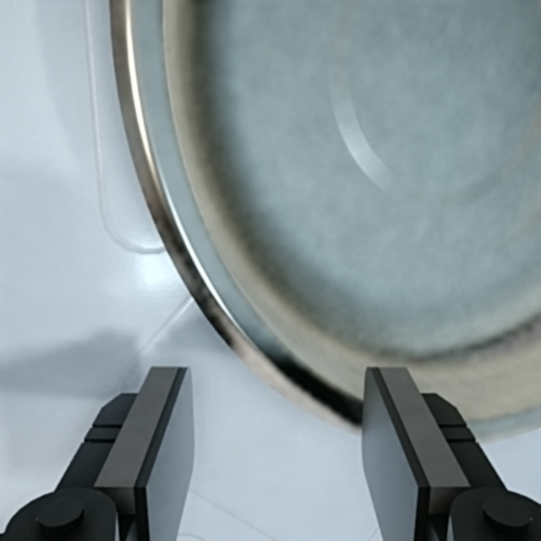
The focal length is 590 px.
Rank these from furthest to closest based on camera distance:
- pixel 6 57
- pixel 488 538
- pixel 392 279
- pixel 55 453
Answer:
pixel 392 279 → pixel 55 453 → pixel 6 57 → pixel 488 538

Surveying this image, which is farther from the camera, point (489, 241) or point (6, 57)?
point (489, 241)

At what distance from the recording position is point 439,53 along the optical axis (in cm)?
13.7

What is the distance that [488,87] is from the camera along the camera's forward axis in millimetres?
145

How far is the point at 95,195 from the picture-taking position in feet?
0.382

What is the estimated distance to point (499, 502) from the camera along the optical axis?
0.220 ft

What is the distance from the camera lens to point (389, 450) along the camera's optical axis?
3.53 inches

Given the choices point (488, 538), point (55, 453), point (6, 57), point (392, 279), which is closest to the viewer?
point (488, 538)

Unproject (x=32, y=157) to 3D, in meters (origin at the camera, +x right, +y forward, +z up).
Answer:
(-0.044, 0.110, 0.021)

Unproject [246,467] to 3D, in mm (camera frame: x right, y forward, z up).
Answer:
(-6, 147, -49)

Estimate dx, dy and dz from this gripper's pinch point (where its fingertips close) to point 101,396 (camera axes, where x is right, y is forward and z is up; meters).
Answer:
(-0.038, 0.021, 0.001)

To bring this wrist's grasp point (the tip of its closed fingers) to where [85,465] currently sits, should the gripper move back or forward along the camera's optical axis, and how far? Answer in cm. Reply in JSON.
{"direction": "back", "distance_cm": 2.2}

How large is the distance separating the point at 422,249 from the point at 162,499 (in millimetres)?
92

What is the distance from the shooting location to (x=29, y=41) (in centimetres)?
10.5

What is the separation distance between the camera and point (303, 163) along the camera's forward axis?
13.0 cm

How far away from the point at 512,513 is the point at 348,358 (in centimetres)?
7.0

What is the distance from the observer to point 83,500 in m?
0.070

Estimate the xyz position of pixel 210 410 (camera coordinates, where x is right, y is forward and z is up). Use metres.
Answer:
(-0.014, 0.139, -0.033)

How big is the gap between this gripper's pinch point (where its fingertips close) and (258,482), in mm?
51

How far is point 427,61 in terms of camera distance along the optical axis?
136mm

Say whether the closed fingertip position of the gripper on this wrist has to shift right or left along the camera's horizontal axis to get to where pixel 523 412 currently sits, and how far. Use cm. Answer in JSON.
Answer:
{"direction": "right", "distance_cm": 5.6}

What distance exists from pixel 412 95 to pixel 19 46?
8.4 centimetres

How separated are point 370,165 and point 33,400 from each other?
0.090 metres

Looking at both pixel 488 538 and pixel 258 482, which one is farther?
pixel 258 482

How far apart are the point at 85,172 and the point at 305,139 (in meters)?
0.047

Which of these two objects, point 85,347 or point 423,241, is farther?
point 423,241
